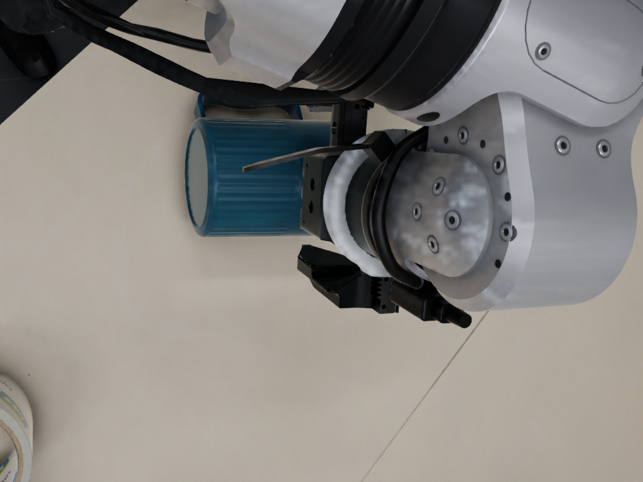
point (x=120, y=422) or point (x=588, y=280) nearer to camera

point (x=588, y=280)

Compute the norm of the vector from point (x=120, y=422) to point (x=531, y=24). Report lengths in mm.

370 millimeters

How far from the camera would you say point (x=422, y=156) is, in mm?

176 millimeters

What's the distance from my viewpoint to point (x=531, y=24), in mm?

125 millimeters

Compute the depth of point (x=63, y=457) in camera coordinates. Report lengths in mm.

376 millimeters

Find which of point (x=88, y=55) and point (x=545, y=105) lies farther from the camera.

point (x=88, y=55)

